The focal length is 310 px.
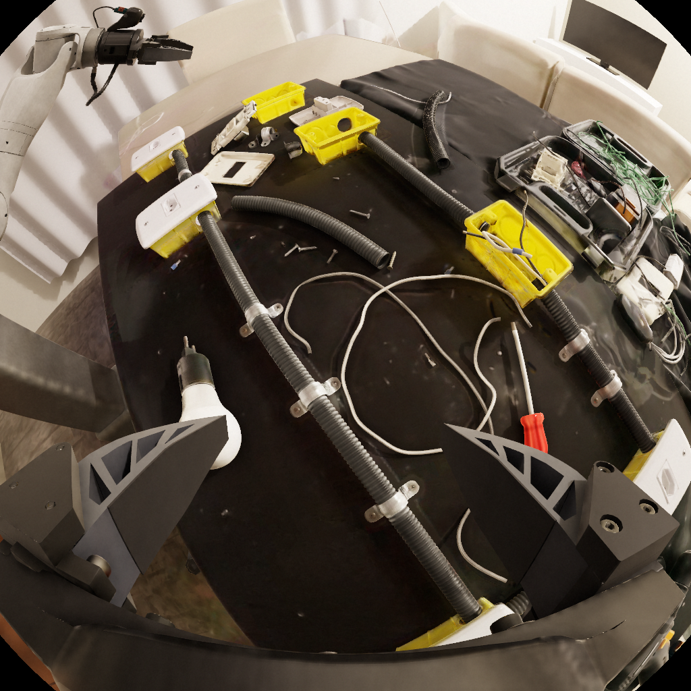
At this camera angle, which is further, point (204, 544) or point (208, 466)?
point (204, 544)

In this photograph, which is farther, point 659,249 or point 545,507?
point 659,249

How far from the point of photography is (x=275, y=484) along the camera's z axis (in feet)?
0.842

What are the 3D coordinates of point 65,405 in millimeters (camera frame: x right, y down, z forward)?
(-439, 95, 341)

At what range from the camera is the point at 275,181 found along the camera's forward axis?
39.0cm

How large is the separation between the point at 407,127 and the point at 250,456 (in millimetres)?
518

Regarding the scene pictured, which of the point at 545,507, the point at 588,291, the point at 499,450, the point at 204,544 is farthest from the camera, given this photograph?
the point at 588,291

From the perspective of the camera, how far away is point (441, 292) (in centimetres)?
30.4

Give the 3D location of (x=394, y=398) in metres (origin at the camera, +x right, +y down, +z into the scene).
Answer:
(0.044, 0.047, 0.273)

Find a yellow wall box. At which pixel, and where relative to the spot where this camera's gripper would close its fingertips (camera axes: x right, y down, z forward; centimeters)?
[519, 263], offset (20.1, -13.4, 18.5)

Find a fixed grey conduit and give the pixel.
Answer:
(308, 395)

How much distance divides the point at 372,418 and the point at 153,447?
0.206 metres

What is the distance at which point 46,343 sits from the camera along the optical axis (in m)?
0.322

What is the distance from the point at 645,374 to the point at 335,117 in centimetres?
54.9

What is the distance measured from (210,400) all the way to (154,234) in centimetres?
22.7

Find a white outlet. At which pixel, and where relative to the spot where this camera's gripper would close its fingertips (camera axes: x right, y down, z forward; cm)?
(159, 231), offset (-22.3, -18.1, 19.6)

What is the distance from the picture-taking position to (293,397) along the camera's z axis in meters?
0.283

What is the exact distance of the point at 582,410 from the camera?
9.65 inches

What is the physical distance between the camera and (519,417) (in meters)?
0.253

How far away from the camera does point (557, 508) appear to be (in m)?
0.062

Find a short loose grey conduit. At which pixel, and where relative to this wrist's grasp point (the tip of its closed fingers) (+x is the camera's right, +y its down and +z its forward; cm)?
(351,241), offset (1.2, -15.1, 19.6)
